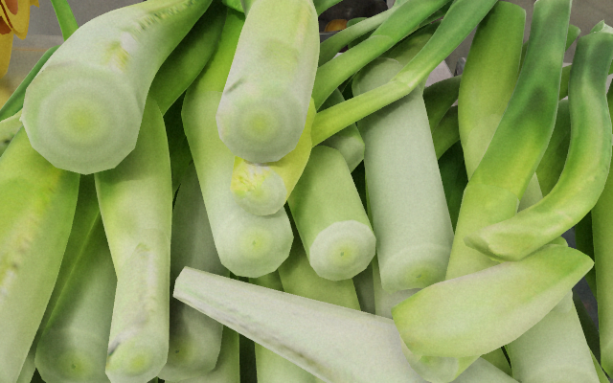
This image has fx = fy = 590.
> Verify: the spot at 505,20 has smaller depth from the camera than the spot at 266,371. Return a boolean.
False
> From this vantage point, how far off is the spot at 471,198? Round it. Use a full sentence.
Relative to the camera, the spot at 471,198 sits at a depth of 19 centimeters.
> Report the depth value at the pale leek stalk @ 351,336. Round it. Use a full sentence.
Along the camera's viewing axis, the pale leek stalk @ 351,336 is 17 centimeters out.
